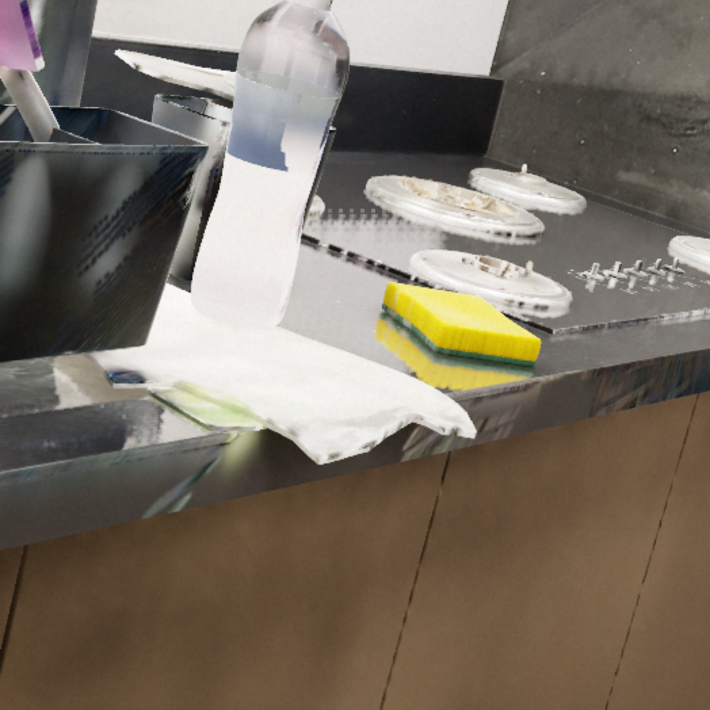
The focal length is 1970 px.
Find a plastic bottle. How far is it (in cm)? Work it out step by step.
Position in the image: (260, 190)
Edge pixels: (233, 326), (306, 6)
Apparent span = √((306 − 233)² + (326 − 6)²) = 328 px
Actual span ≈ 20.4 cm
Distance = focal length × actual span / apparent span = 1970 × 20.4 / 328 = 122.5 cm
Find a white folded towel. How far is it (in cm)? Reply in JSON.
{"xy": [365, 412], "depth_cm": 112.9}
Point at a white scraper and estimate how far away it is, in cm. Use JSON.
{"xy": [206, 80], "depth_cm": 141.1}
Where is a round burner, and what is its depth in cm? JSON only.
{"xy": [688, 247], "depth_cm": 200.8}
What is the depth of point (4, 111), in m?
1.022
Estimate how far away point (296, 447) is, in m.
1.100
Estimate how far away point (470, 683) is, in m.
1.575
